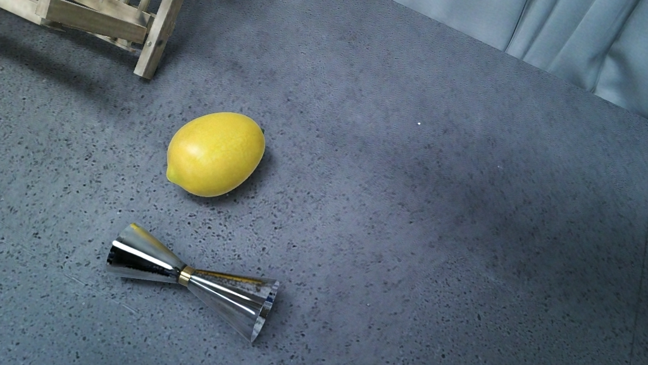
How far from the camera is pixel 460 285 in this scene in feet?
1.276

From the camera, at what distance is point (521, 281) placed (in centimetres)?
40.1

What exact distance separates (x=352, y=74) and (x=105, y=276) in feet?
1.078

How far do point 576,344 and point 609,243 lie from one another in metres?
0.120

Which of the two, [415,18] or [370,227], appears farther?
[415,18]

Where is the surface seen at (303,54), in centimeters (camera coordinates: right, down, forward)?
(-2.4, -14.8, 53.3)

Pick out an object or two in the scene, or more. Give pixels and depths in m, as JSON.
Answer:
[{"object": "yellow lemon", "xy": [222, 139], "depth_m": 0.366}, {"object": "silver metal jigger", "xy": [136, 258], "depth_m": 0.321}]

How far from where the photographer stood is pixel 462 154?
0.479 meters

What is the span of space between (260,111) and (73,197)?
0.187 meters

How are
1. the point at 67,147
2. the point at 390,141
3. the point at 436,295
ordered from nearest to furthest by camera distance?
the point at 436,295 → the point at 67,147 → the point at 390,141

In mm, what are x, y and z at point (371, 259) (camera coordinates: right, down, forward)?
(40, 65, 390)

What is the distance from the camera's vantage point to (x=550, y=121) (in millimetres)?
532

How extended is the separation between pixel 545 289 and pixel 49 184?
1.408ft

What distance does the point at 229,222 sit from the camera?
38.9cm

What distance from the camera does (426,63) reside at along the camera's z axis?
55.9 centimetres

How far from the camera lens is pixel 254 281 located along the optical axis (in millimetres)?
318

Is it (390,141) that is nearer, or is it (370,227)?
(370,227)

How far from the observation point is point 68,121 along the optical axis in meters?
0.424
